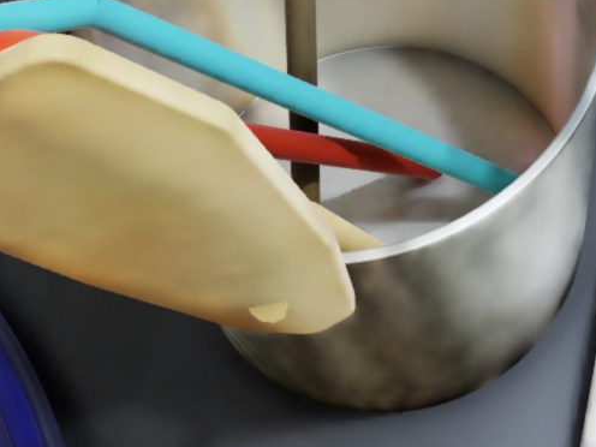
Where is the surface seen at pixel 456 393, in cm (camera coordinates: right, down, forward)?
(5.0, 5.4, 49.4)

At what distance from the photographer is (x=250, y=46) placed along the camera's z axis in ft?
1.685

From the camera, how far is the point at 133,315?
52.7 centimetres

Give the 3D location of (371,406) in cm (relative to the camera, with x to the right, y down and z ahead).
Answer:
(2.3, 5.8, 49.5)

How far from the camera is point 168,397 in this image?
51.6cm

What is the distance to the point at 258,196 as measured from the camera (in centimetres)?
28.0

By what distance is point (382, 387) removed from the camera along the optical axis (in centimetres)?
47.0

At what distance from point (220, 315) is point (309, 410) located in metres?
0.184

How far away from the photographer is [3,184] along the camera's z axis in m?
0.274

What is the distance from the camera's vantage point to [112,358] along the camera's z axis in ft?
1.715

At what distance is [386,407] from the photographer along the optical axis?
0.496m

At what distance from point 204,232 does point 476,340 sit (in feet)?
0.566

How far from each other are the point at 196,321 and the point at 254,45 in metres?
0.094

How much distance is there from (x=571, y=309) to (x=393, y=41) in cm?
11.1

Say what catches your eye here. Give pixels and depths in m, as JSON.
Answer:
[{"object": "beige spatula", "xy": [119, 156], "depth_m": 0.266}, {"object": "brown utensil handle", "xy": [299, 16], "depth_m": 0.430}]
